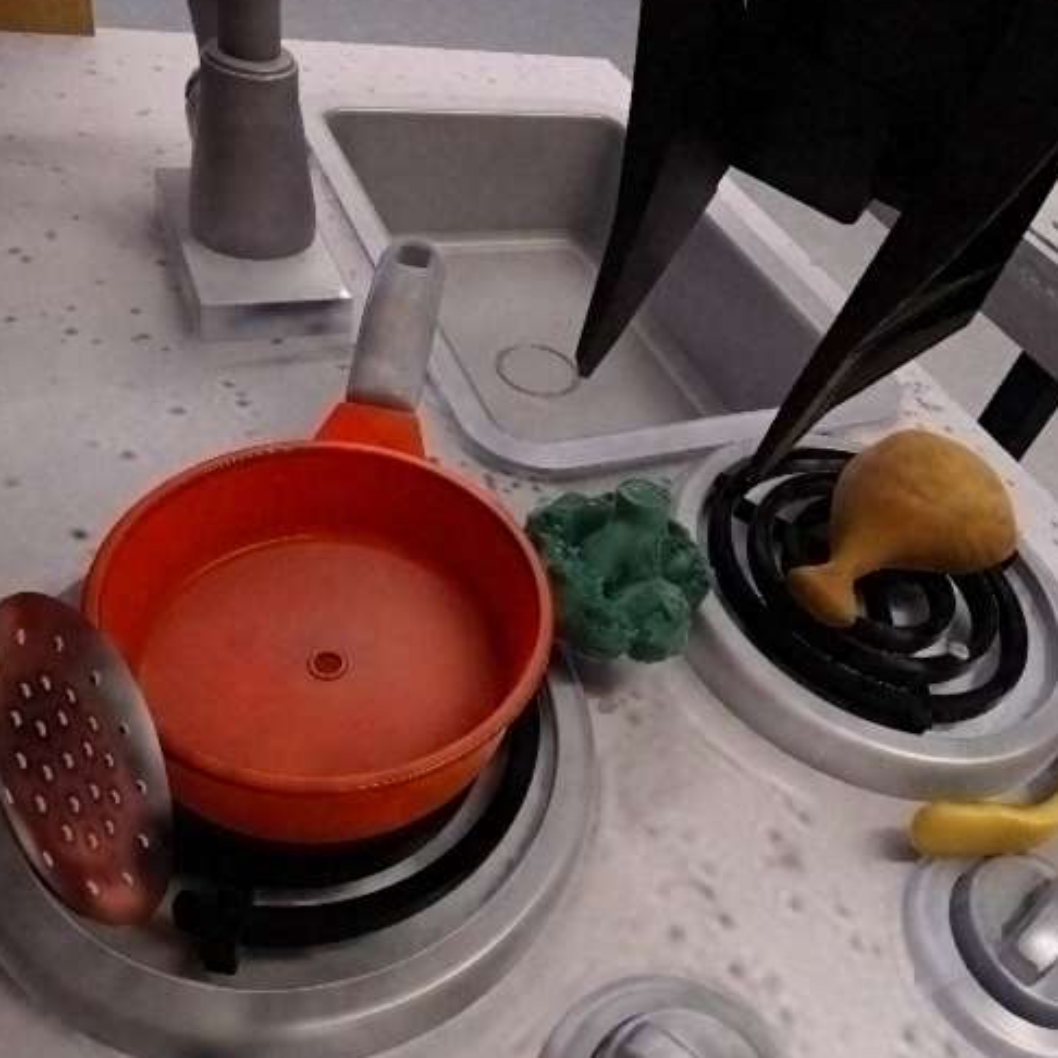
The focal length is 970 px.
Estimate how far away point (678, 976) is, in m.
0.20
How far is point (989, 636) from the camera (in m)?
0.27
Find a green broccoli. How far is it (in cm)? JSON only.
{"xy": [654, 593], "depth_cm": 23.2}
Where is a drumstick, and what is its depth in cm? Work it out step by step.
Position in the image: (941, 482)
Edge pixels: (861, 451), (910, 570)
Apparent size = √((910 − 861)² + (570 − 451)²) = 129 px
True size ≈ 3.7 cm
Depth = focal length × true size / apparent size = 970 × 3.7 / 129 = 27.8 cm
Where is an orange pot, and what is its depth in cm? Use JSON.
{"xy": [277, 702], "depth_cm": 20.3}
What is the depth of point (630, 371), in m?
0.47
